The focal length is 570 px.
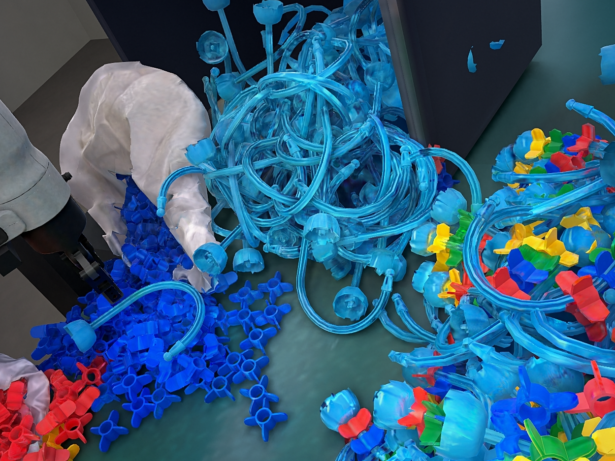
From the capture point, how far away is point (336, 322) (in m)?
0.800

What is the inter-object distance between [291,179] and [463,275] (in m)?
0.274

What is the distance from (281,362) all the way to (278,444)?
4.52 inches

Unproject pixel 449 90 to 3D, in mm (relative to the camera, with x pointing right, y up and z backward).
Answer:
(205, 202, -823)

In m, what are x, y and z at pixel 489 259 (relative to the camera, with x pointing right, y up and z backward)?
(0.198, -0.031, -0.619)

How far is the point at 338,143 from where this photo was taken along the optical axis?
2.561 ft

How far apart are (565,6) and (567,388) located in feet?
3.337

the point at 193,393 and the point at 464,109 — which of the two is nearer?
the point at 193,393

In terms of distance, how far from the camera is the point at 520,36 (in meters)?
0.978

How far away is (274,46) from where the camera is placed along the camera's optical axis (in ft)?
4.526

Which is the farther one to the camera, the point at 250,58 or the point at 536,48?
the point at 250,58

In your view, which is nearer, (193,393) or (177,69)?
(193,393)

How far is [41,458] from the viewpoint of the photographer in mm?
728

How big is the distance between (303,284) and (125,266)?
31.6 cm

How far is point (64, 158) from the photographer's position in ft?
3.359

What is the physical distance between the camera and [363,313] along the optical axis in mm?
773

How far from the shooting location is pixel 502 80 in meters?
0.965
